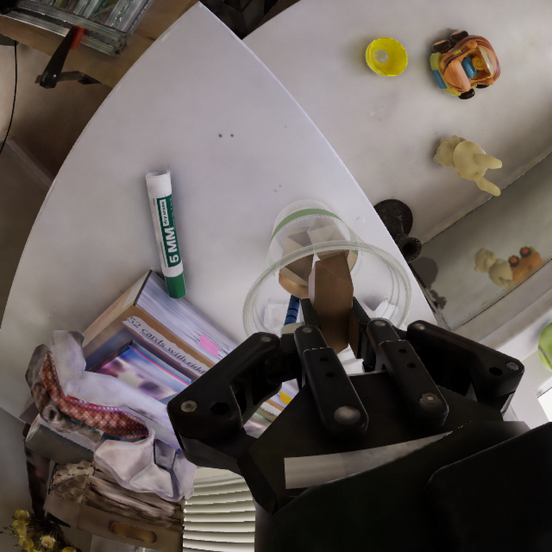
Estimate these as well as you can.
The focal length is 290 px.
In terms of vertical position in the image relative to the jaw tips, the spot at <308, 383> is further down.
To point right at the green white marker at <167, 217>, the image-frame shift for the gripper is up.
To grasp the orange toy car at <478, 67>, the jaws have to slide right.
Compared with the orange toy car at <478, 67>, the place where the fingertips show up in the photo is lower.
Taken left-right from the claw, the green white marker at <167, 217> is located 11.4 centimetres to the left.
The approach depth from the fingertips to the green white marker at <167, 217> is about 6.1 centimetres.
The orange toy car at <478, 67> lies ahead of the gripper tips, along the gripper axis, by 17.9 centimetres.
